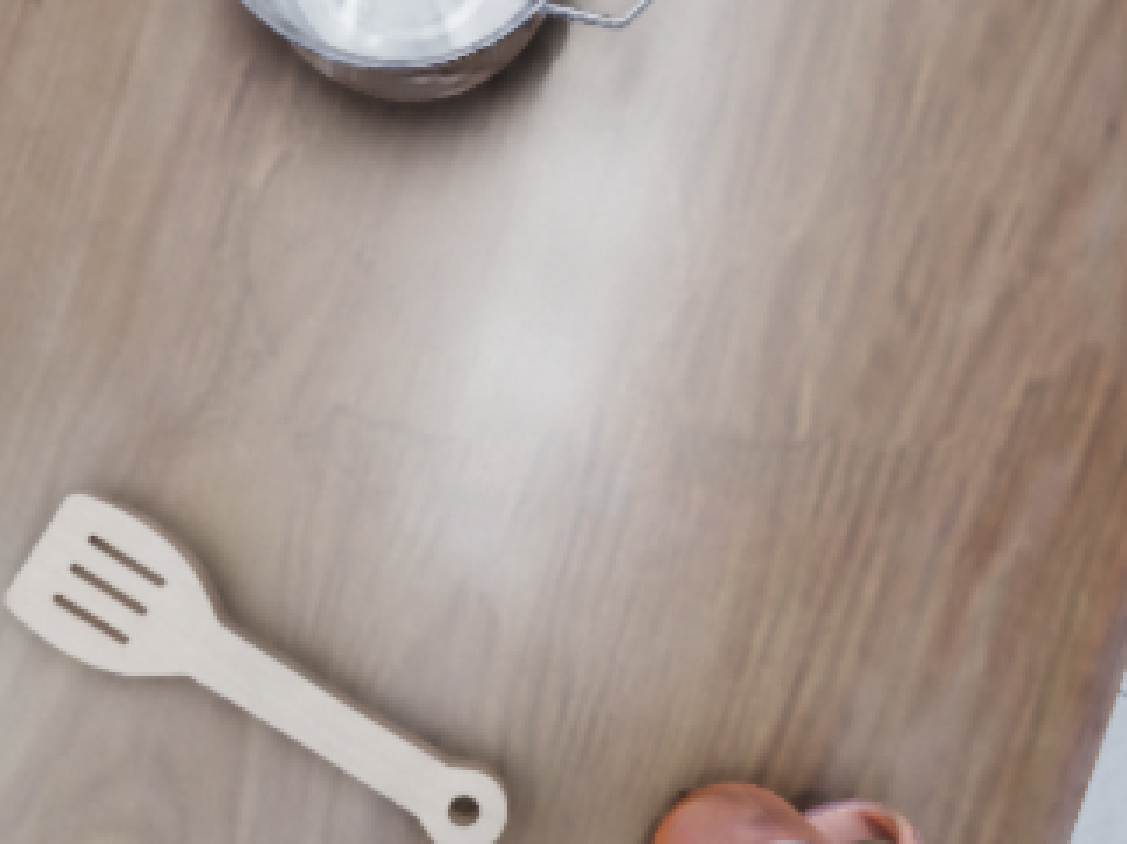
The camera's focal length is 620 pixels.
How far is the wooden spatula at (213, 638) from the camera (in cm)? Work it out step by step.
Physical span ≈ 14.9 cm
Opposite edges: (35, 546), (507, 791)
Apparent span = √((507 - 35)² + (791 - 546)²) = 532 px
Depth = focal length × physical span / apparent span = 620 × 14.9 / 532 = 17.4 cm
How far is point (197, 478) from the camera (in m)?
0.181
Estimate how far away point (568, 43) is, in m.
0.180
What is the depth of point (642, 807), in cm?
18.8
